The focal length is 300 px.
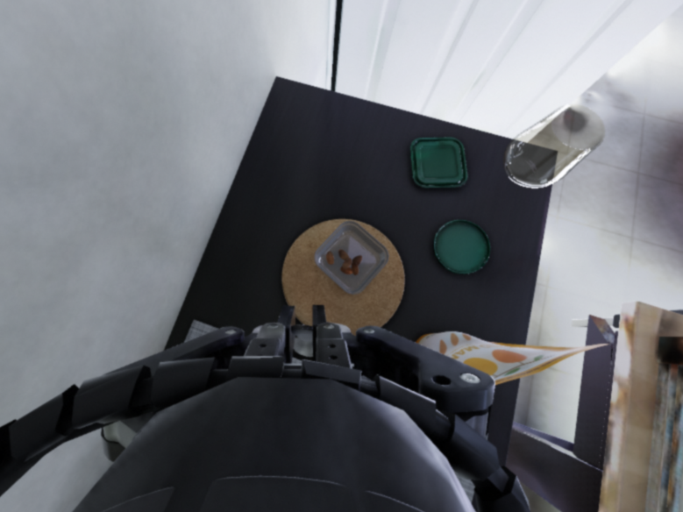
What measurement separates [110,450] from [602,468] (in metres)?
0.660

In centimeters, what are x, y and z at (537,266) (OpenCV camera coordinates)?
(29.5, 1.7, 48.8)

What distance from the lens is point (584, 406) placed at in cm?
54.4

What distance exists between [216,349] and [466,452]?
0.317ft

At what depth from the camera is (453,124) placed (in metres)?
0.541

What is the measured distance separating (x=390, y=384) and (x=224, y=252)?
43.0 centimetres

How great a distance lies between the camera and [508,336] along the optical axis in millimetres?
455

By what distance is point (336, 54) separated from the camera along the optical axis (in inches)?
36.59

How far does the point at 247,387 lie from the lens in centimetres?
4.8

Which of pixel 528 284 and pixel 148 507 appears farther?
pixel 528 284

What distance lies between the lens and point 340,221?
466 mm

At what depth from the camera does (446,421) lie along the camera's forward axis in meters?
0.066

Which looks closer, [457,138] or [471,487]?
[471,487]

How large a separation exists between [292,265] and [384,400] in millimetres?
390

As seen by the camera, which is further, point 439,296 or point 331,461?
point 439,296

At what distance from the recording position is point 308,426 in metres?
0.040

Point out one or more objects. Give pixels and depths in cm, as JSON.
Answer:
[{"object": "green square lid", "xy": [430, 167], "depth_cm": 51.0}, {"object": "clear glass jar", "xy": [544, 141], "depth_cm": 43.1}, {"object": "clear container", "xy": [360, 244], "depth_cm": 45.9}, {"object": "green round lid", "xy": [457, 246], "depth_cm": 48.1}]

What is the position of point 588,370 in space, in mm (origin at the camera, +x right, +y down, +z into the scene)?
(432, 205, 562)
